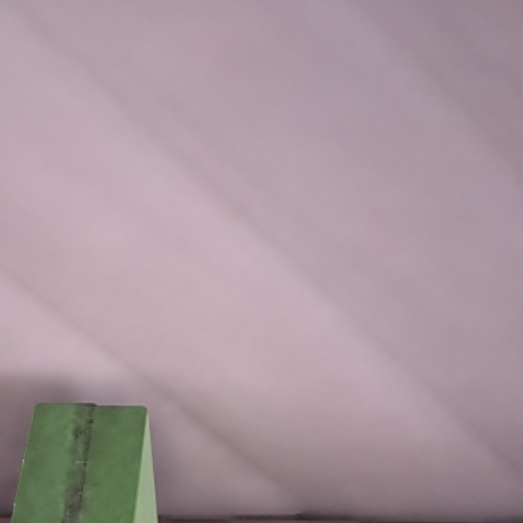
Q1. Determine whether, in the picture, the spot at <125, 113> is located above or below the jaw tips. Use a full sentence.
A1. The spot at <125, 113> appears above the jaw tips in the picture.

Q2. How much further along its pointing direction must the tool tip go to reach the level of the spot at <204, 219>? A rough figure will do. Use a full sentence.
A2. Only counting the approach direction, the spot at <204, 219> is forward of the fingertip plane by 1 cm.

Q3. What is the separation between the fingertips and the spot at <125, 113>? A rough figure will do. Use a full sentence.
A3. The gap from the gripper tips to the spot at <125, 113> is around 4 cm.

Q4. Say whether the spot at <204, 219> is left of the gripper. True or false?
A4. False.

